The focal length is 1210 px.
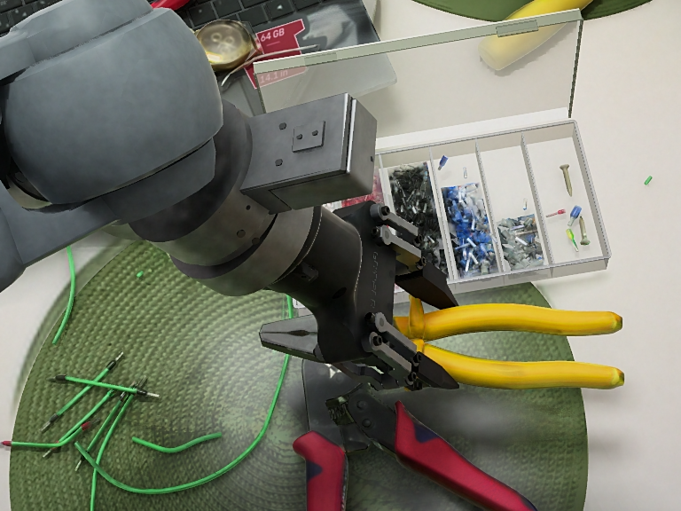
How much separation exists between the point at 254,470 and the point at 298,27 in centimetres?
32.1

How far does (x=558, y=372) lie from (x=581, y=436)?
0.270ft

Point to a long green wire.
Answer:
(231,465)

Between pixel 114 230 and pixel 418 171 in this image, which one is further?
pixel 418 171

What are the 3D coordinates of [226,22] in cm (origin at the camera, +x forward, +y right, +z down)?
(86.7, -8.2, -16.7)

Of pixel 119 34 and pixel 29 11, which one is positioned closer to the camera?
pixel 119 34

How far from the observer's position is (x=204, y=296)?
2.768ft

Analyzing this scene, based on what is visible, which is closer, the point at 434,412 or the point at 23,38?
the point at 23,38

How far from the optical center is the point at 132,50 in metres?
0.483

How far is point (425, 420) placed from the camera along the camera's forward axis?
79.0 cm

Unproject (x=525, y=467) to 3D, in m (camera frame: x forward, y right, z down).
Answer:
(0.770, 0.118, 0.135)

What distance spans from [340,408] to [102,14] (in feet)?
1.212

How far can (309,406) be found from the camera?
0.783 m

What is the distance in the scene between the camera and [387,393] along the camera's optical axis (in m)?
0.800

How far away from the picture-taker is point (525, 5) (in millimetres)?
906

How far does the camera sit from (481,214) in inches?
33.17

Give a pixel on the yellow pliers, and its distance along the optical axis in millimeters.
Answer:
[513, 317], 730 millimeters

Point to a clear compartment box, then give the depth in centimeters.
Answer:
(449, 70), 79.8 centimeters

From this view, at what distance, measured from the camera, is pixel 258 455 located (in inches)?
31.11

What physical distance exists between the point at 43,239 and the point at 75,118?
5.5cm
